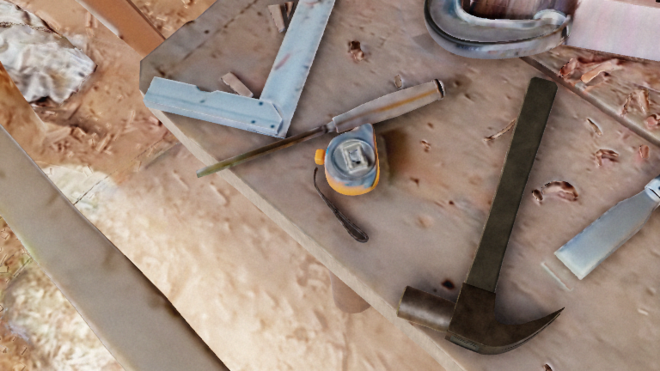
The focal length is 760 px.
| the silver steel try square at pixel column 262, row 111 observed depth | 30.6in |
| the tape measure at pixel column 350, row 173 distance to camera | 28.1in |
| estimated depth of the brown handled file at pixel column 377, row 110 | 30.0in |
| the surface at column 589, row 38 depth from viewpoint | 31.0in |
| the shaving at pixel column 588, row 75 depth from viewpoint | 30.8in |
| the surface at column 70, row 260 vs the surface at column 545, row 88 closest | The surface at column 70, row 260 |
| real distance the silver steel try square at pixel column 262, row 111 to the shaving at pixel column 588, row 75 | 13.2in |
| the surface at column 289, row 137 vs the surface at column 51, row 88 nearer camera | The surface at column 289, row 137 |
